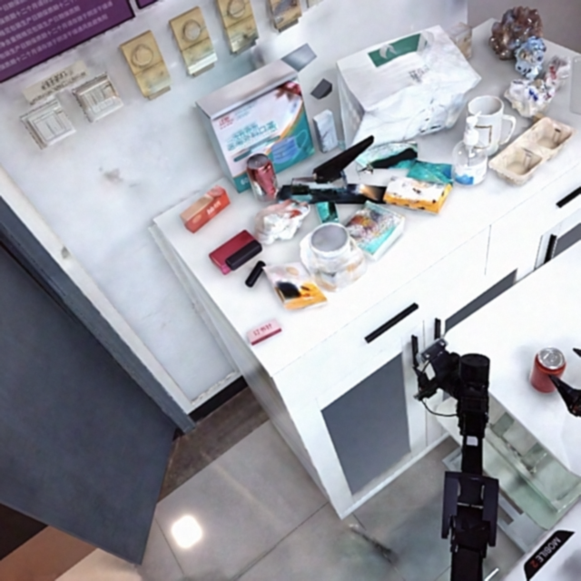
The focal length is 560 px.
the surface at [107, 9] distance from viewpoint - 120cm.
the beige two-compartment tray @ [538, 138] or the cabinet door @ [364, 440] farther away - The cabinet door.
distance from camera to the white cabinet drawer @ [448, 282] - 131cm.
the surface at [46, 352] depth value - 156cm.
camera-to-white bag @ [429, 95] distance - 132cm.
